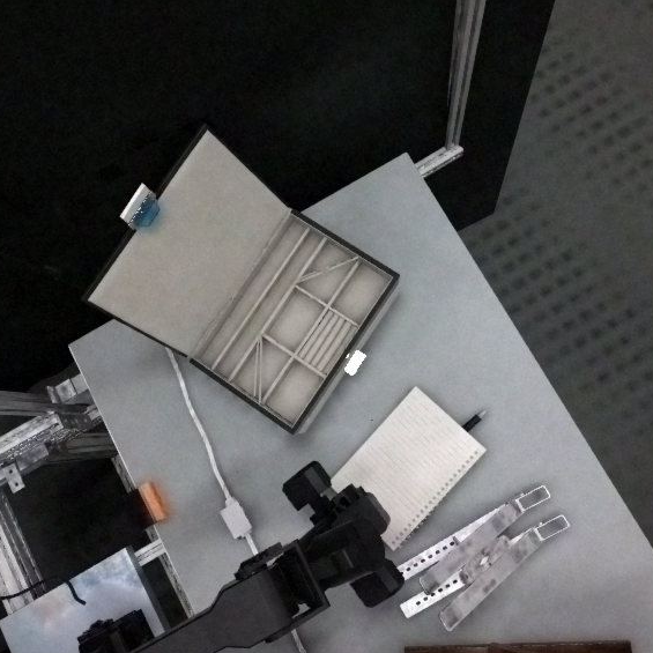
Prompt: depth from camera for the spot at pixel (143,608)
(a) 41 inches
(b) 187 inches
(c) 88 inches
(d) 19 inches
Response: a

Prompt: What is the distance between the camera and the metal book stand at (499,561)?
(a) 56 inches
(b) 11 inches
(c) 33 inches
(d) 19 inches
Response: c

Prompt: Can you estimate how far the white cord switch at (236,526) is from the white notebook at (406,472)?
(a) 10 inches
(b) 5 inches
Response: a

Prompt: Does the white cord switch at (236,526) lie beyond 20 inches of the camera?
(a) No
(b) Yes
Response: b

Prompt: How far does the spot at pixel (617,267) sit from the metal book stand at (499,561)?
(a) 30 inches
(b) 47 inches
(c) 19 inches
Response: b

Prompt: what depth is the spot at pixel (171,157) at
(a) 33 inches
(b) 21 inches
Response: a

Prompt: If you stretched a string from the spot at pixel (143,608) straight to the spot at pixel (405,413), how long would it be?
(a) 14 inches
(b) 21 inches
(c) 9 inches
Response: b

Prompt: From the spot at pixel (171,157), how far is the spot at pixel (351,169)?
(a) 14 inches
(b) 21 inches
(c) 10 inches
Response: a

